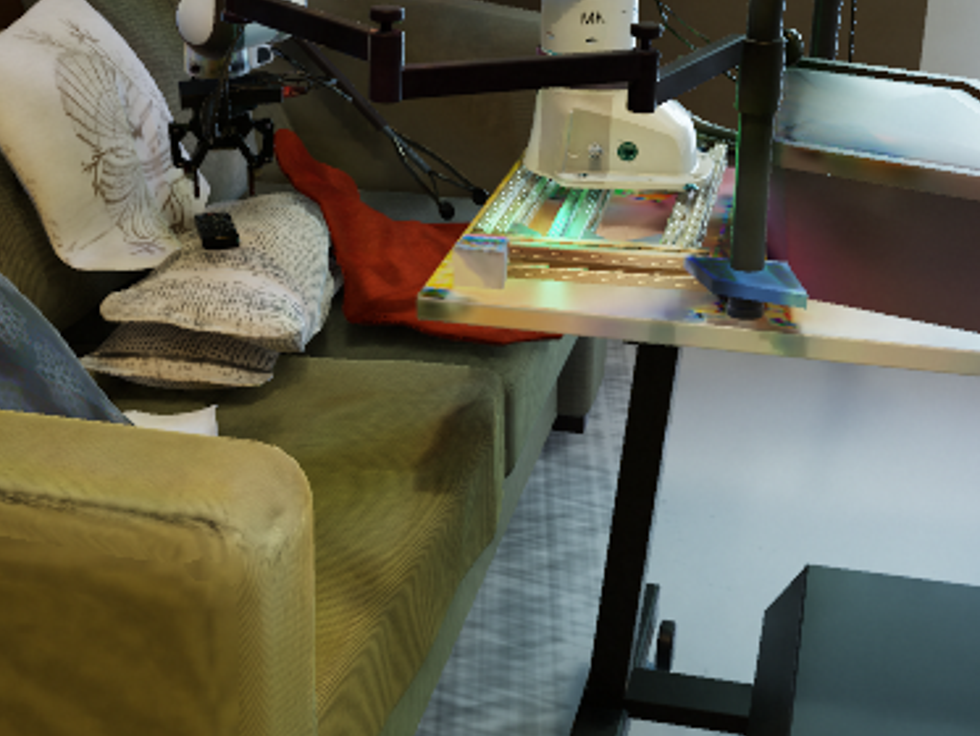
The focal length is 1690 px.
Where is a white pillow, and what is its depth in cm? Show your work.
Location: (109, 174)
Edge pixels: (19, 18), (160, 262)
Apparent size = sqrt((160 - 19)**2 + (262 - 18)**2) = 282 px
Real size ~ 39.6 cm
Depth = focal length * real size / apparent size = 1690 * 39.6 / 282 = 237.3 cm
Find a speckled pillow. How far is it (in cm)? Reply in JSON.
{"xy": [277, 303], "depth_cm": 219.2}
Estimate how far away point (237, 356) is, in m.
2.205
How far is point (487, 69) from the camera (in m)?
1.374
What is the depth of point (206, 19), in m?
2.075
